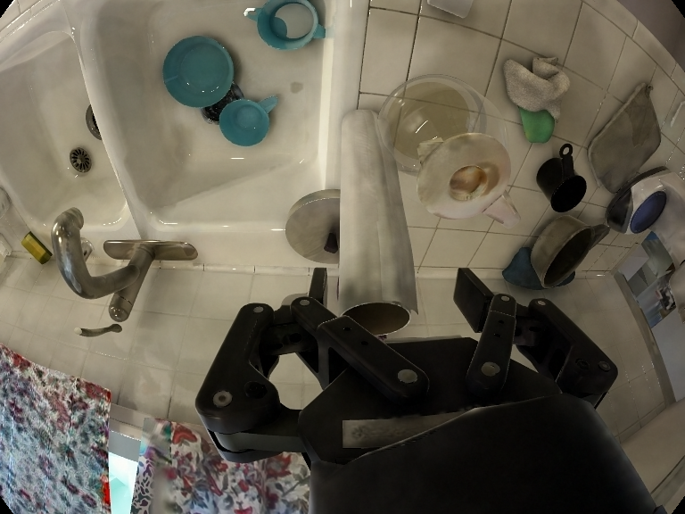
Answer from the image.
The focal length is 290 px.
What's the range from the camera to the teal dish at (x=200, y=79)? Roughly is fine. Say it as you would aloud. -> forty-four centimetres
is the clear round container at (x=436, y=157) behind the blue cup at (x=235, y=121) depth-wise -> no
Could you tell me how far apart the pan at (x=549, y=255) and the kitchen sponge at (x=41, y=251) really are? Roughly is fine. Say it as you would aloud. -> one hundred twenty-one centimetres
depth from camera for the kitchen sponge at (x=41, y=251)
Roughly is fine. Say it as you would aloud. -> forty-seven centimetres
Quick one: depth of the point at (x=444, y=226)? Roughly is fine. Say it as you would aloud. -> fifty centimetres
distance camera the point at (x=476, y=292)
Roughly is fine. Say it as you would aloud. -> thirteen centimetres
